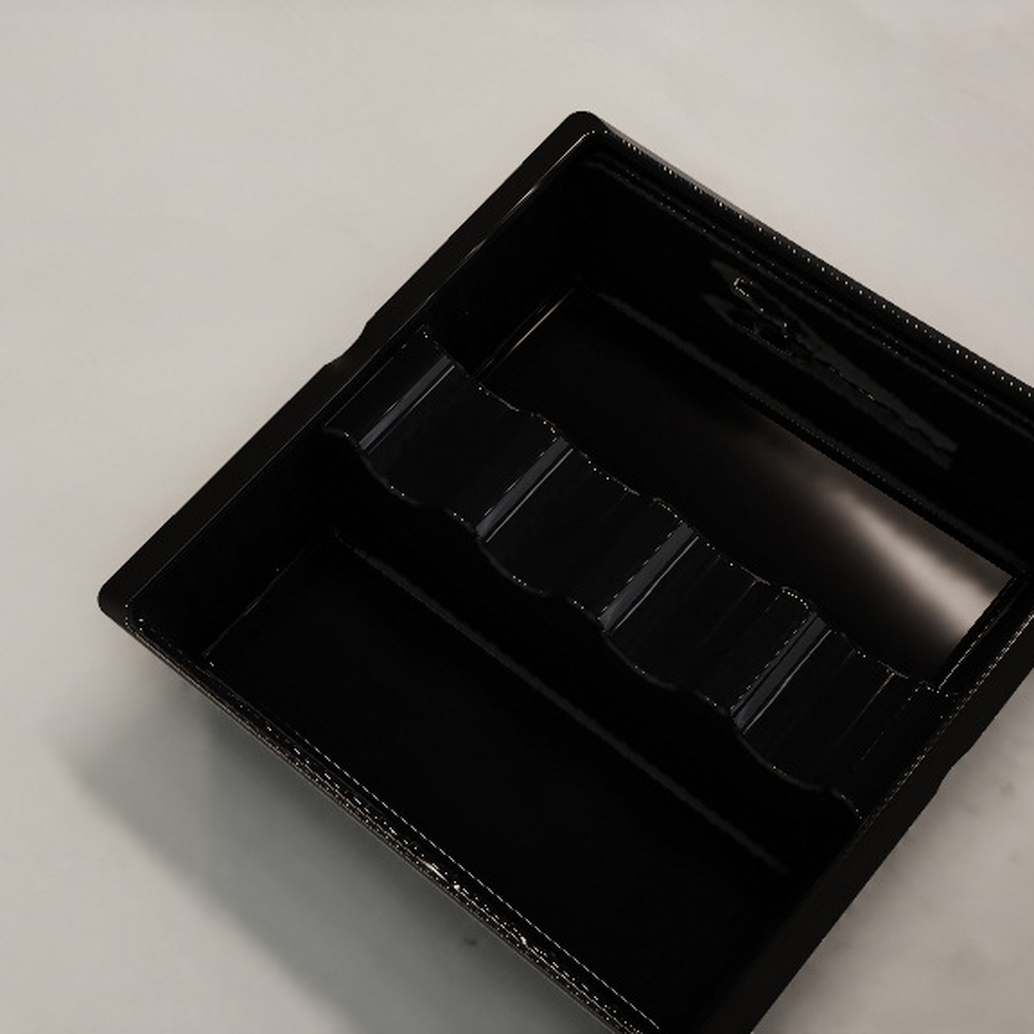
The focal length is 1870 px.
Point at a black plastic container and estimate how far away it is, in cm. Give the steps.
Location: (525, 623)
Edge pixels: (393, 852), (844, 273)
Apparent size = sqrt((844 - 393)^2 + (852 - 273)^2) = 734 px
Real size: about 15.3 cm
Distance = focal length * real size / apparent size = 1870 * 15.3 / 734 = 39.0 cm
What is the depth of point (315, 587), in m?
0.407
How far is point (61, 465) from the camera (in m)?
0.427
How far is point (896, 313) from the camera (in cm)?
38.4
